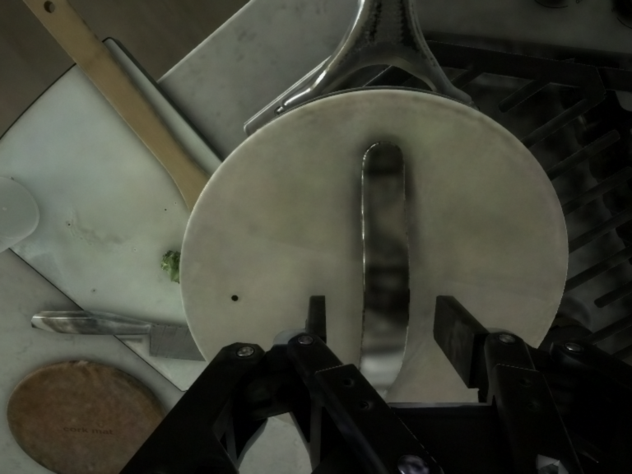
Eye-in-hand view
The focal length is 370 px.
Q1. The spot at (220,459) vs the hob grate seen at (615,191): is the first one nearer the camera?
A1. yes

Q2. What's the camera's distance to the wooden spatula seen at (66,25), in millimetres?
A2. 283 mm

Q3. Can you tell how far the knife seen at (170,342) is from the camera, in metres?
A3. 0.389 m

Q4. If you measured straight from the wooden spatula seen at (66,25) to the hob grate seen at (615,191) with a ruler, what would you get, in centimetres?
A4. 46.6 cm

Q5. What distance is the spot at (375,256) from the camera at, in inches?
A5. 6.4 in

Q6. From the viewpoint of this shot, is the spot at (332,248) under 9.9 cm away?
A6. no

